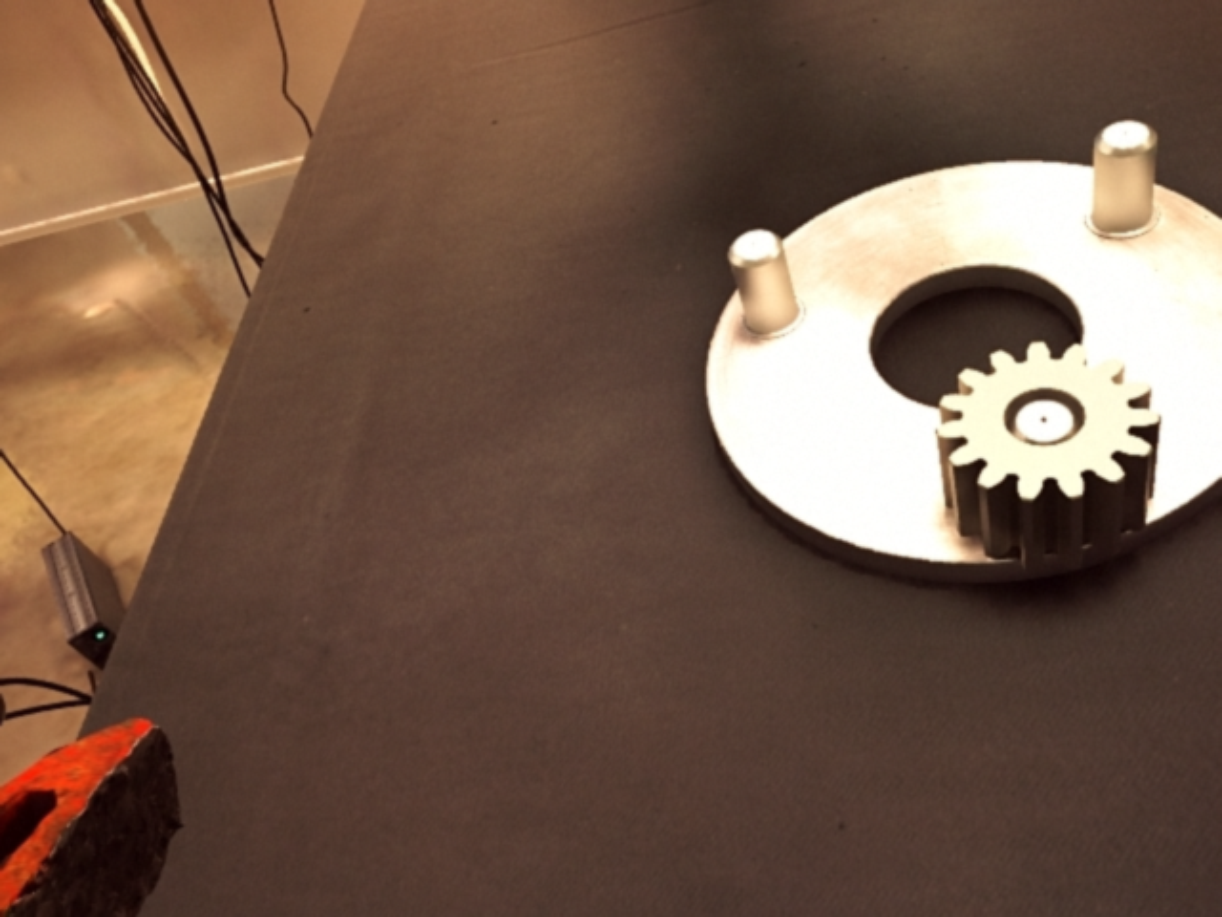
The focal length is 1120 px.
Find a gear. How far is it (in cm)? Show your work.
Location: (1087, 511)
Edge pixels: (939, 456), (1156, 456)
Size in pixels = 1156 - 939 = 217 px
True size ≈ 4.1 cm
Distance = focal length * true size / size in pixels = 1120 * 4.1 / 217 = 21.2 cm
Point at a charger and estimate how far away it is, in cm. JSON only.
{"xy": [75, 587], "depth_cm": 155.8}
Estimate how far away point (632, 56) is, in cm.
43.4
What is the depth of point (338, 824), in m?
0.255
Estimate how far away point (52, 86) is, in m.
1.421
